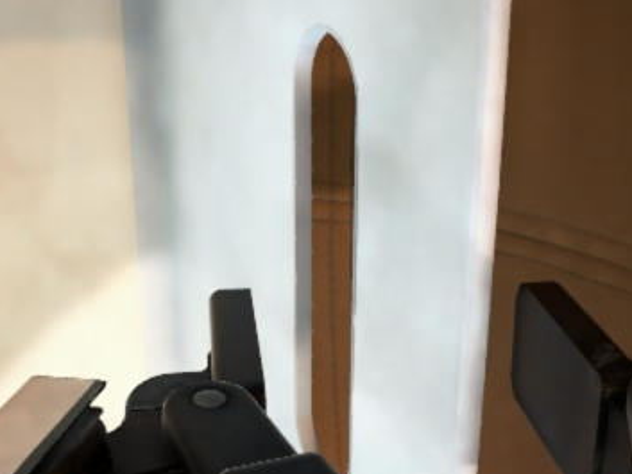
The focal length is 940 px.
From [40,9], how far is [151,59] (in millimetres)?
33

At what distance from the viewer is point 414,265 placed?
0.530 ft

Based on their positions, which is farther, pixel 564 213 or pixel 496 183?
pixel 564 213

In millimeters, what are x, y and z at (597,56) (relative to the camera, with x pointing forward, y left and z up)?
(219, -63, 41)

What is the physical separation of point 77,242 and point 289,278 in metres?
0.10

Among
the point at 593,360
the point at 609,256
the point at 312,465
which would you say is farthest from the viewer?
the point at 609,256

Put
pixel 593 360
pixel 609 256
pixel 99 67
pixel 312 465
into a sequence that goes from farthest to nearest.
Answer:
pixel 99 67 > pixel 609 256 > pixel 593 360 > pixel 312 465

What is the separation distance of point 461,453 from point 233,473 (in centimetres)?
7.0

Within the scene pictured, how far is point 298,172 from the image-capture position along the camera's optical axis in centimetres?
19.9

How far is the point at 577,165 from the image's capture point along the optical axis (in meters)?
0.23

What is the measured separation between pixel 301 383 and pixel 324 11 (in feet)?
0.28

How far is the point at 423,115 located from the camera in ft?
0.50

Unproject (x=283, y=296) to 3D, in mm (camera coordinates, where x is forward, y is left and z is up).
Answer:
(214, 7, -13)

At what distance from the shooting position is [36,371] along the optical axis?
0.29 metres

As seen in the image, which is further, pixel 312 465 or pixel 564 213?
pixel 564 213

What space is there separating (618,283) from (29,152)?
0.16 m

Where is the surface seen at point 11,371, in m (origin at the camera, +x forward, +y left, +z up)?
(0.283, 0.093, -0.041)

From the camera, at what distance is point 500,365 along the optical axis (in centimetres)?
26.3

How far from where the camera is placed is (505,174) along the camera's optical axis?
247 millimetres

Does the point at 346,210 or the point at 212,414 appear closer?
the point at 212,414

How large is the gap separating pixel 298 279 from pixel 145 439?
9.0 centimetres

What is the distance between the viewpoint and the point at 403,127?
0.16 meters

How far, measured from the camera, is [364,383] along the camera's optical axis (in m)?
0.18
